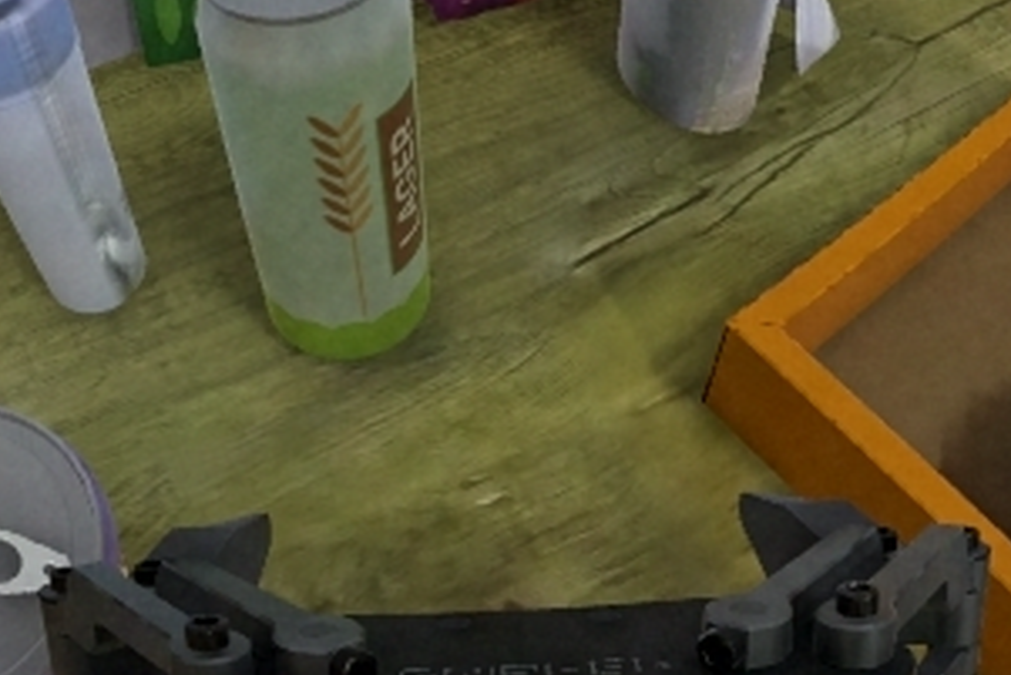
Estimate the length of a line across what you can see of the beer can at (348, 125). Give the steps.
Physical size ~ 6.0 cm
Endpoints: (228, 156), (415, 109)
Size in the image = sqrt((415 - 228)**2 + (156 - 109)**2) = 193 px
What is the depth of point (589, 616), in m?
0.134
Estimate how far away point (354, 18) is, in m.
0.282
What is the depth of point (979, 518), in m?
0.287
